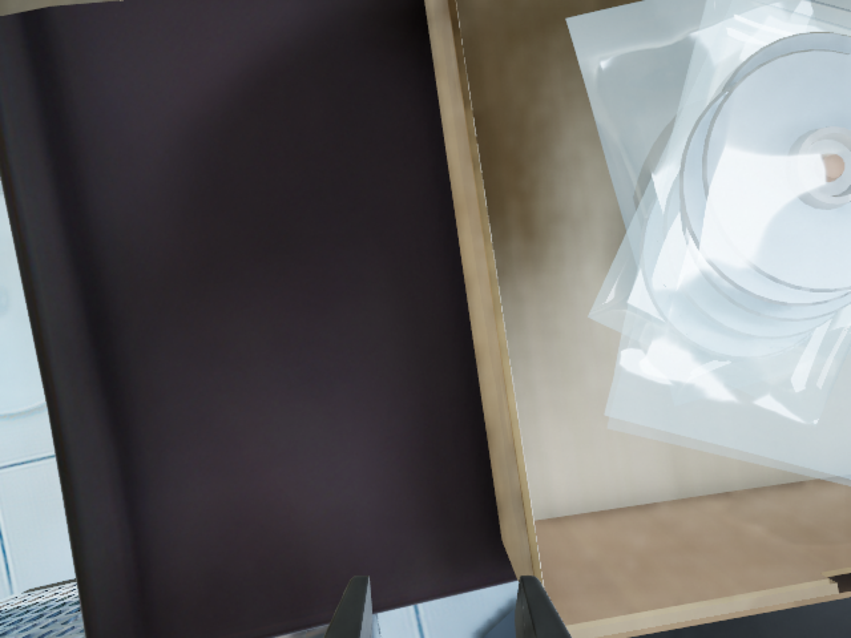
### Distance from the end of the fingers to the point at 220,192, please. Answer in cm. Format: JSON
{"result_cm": 16.0}

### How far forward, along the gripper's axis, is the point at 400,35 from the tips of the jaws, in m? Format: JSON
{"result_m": 0.174}

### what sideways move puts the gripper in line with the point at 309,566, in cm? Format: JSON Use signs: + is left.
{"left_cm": 4.5}

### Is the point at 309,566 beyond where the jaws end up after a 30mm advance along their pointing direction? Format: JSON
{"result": true}

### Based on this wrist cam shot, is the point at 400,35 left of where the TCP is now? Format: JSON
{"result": true}

